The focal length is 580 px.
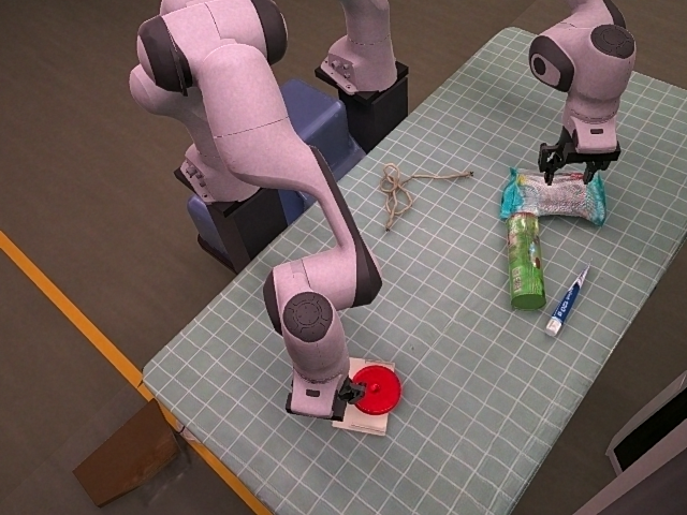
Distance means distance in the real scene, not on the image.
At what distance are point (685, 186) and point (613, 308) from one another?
0.38 metres

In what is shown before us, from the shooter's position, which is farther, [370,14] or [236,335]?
[370,14]

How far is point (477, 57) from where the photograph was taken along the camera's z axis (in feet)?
5.35

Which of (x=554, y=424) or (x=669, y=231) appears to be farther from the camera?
(x=669, y=231)

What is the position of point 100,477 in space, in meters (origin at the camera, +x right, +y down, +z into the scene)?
(-0.747, 0.678, 1.777)

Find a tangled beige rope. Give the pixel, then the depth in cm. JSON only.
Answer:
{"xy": [388, 224], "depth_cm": 130.9}

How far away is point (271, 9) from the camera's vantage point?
83.3 cm

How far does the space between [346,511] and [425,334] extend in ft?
1.20

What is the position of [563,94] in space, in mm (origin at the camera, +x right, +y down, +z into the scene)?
(574, -425, 1514)

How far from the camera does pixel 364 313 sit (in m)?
1.21

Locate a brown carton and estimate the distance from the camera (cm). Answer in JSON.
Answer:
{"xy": [142, 433], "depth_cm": 184.3}

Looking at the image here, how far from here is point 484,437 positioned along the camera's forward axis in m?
1.04

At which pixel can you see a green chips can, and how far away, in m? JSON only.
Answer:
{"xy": [531, 283], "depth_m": 1.130}

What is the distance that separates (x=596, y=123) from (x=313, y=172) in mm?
529

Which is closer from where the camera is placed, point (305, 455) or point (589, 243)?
point (305, 455)

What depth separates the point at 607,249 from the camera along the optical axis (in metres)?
1.24

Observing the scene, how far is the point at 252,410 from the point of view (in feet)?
3.64

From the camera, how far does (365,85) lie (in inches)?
61.06

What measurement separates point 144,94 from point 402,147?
0.64m

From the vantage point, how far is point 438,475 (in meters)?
1.01
